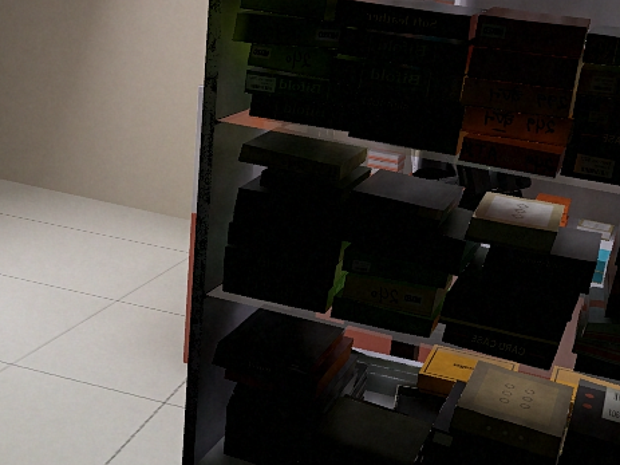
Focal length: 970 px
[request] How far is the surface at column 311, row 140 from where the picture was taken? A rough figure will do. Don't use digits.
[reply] Forty-five inches
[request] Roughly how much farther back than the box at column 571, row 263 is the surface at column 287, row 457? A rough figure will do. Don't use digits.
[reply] Seven inches
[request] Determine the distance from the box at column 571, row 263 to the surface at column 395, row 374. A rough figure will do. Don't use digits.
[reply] Nineteen inches
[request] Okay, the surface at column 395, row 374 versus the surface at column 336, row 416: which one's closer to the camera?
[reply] The surface at column 336, row 416
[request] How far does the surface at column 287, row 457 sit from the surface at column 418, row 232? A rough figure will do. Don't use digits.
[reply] Thirteen inches
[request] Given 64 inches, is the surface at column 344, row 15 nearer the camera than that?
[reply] Yep
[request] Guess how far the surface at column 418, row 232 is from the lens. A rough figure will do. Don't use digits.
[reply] Forty-one inches
